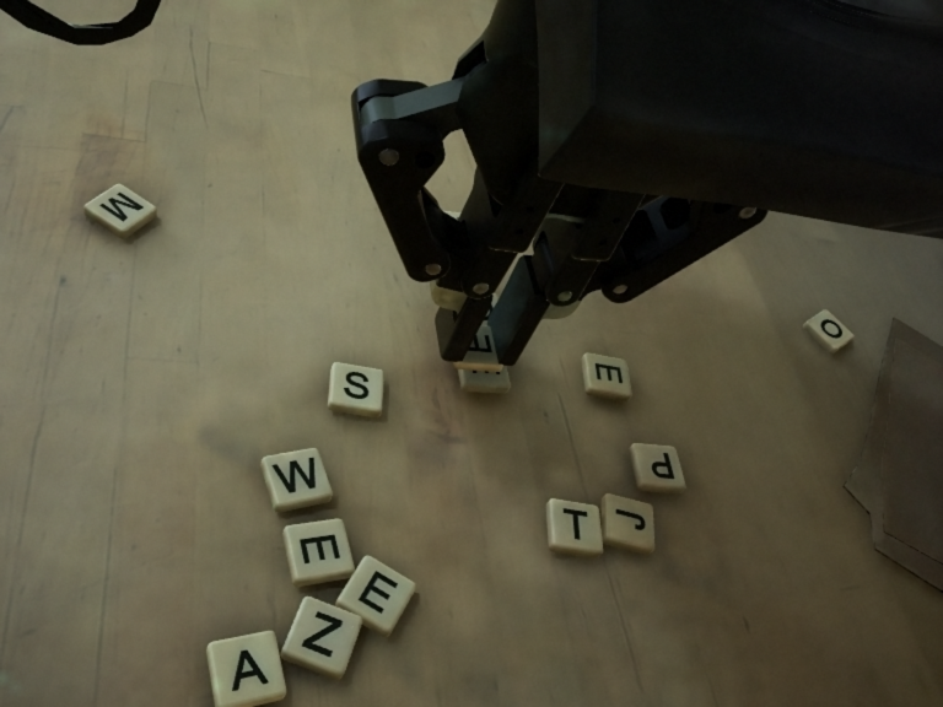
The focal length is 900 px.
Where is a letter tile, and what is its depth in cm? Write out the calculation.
Position in the image: (258, 665)
Opposite edges: (210, 678), (280, 664)
Apparent size = sqrt((280 - 210)^2 + (678 - 664)^2) = 71 px
Real size ≈ 1.9 cm
Distance = focal length * real size / apparent size = 900 * 1.9 / 71 = 24.1 cm
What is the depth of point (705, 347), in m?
0.395
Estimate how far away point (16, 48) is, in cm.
37.6
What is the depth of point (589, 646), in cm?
29.0
